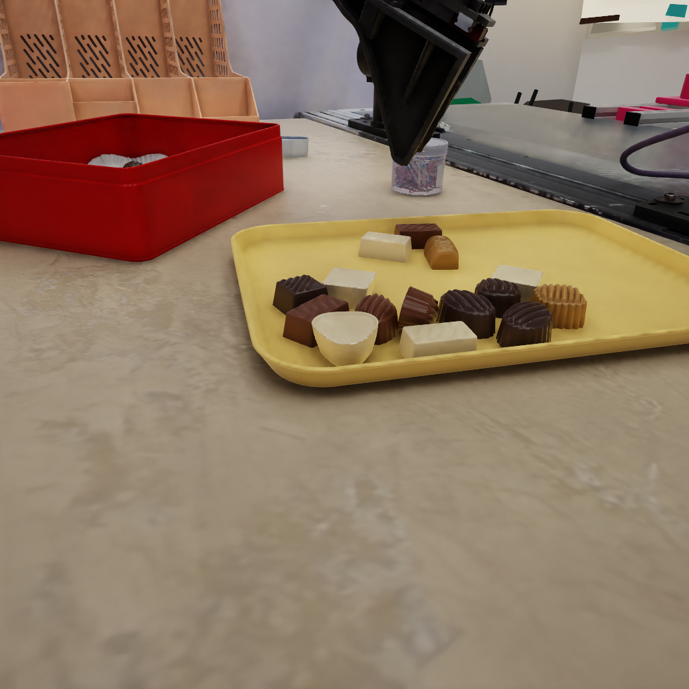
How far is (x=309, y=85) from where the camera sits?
1.15 meters

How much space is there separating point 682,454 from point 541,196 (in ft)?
1.41

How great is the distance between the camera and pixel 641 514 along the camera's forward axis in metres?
0.20

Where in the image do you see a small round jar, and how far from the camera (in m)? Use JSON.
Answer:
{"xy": [430, 169], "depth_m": 0.573}

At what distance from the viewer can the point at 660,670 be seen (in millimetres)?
148

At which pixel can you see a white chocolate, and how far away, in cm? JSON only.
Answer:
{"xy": [340, 332], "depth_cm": 27.4}

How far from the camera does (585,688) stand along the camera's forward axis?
5.65 inches

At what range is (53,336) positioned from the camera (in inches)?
11.93

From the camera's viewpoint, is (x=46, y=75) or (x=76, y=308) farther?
(x=46, y=75)

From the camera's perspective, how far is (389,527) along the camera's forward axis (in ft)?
0.62

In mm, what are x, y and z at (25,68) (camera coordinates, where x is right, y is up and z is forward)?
(-526, 455, 924)

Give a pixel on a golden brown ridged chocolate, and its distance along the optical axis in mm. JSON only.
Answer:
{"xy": [443, 259], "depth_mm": 386}

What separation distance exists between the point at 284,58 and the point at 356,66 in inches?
6.29

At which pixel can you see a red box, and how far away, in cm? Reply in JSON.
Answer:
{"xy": [186, 182], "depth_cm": 43.0}

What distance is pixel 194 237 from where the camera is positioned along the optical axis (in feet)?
1.49

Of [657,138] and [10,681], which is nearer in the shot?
[10,681]

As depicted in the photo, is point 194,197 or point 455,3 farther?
point 194,197

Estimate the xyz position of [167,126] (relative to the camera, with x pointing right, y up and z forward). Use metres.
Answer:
(-0.194, 0.240, 0.616)

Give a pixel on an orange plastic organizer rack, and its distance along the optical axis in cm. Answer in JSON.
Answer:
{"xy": [55, 97], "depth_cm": 69.5}

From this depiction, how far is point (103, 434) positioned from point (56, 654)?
0.314 feet

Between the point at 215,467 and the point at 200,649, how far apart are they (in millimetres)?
73

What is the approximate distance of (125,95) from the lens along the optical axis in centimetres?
77.6
